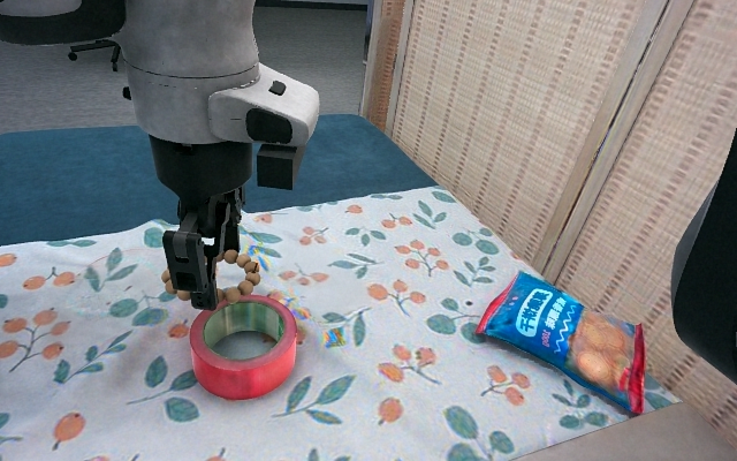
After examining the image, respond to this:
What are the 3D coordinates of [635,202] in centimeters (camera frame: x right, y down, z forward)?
(37.6, -4.0, 64.1)

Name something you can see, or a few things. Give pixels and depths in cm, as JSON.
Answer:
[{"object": "red tape roll", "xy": [264, 380], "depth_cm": 43.1}, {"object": "wooden bead bracelet", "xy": [249, 282], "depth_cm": 43.0}]

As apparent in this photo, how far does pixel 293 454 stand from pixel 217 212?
8.71 inches

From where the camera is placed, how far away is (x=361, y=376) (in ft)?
1.548

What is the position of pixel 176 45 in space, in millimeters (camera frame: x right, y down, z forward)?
(-115, -111, 273)

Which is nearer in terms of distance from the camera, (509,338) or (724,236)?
(724,236)

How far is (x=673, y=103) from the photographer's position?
57.0 centimetres

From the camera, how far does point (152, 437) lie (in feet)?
1.301

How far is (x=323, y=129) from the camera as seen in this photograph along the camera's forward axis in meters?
0.975

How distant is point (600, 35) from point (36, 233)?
0.797 meters

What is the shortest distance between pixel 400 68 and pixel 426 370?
0.690m

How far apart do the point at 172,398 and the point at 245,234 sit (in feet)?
0.807

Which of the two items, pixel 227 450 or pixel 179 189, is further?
pixel 227 450

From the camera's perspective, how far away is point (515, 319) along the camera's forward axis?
0.528 meters

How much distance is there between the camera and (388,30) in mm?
1019

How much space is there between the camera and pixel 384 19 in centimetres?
99.4

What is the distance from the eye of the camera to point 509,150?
79.3 cm

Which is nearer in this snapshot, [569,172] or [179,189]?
[179,189]
